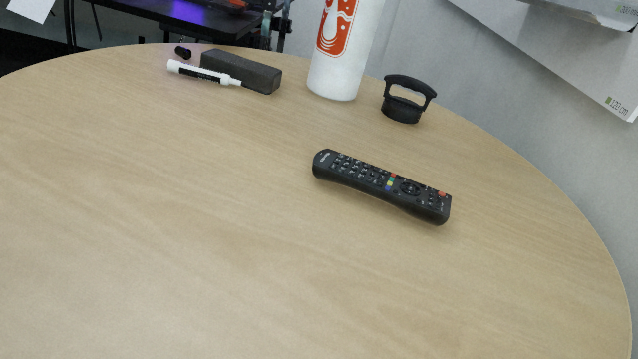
the white flask at (x=338, y=80) camera distance (inches): 26
the point at (x=599, y=165) → the white marker at (x=207, y=75) length (inches): 23
the black remote control at (x=400, y=189) to the white flask at (x=338, y=80) straight line (inches): 11
depth at the white marker at (x=207, y=75) (inches): 24
the black flask lid at (x=407, y=115) range from camera (inches): 26
direct distance the point at (x=151, y=73)–the black flask lid at (x=407, y=115) (inches): 16
